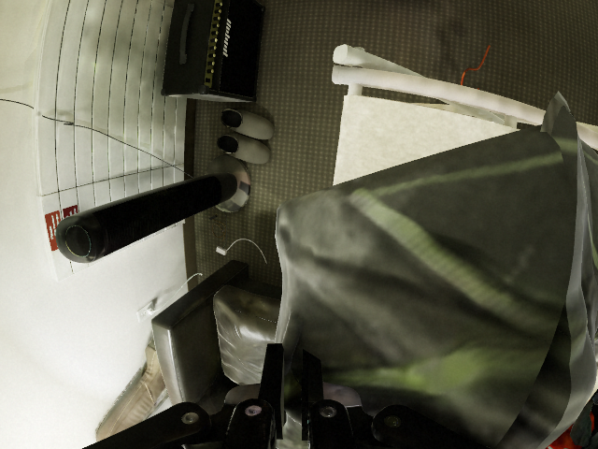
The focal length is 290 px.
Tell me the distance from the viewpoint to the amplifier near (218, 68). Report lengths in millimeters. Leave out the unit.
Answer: 928
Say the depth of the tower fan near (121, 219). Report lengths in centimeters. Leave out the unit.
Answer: 71.1
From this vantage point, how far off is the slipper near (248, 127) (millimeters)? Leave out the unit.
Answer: 1229
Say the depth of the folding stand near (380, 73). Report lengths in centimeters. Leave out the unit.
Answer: 17.2
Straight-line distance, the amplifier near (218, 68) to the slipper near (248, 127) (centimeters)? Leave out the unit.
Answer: 33.9
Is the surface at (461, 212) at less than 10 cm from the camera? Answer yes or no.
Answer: Yes.
